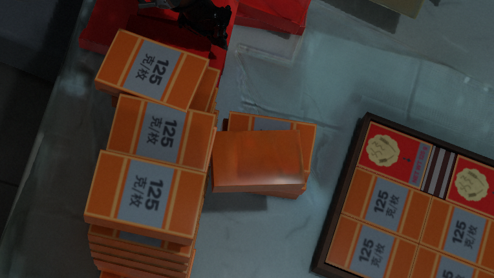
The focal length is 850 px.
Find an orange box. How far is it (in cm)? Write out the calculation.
Location: (159, 82)
Opposite edges: (104, 57), (198, 90)
Size in pixels = sqrt((198 - 104)^2 + (90 - 57)^2) = 100 px
True size: about 15.7 cm
Depth = focal length * true size / size in pixels = 850 * 15.7 / 100 = 133.4 cm
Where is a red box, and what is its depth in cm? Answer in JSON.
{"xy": [276, 0], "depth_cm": 170.0}
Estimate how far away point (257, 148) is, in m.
1.443
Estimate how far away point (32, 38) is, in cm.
213.0
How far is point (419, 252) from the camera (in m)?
1.579
